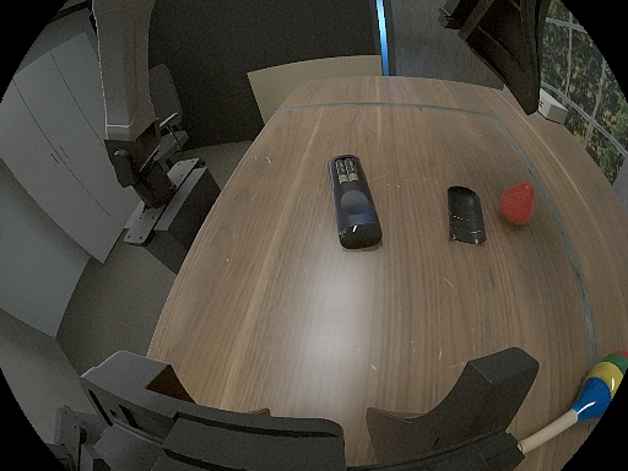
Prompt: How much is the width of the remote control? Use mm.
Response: 41

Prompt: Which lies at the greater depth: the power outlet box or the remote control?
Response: power outlet box

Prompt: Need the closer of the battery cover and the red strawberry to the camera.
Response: red strawberry

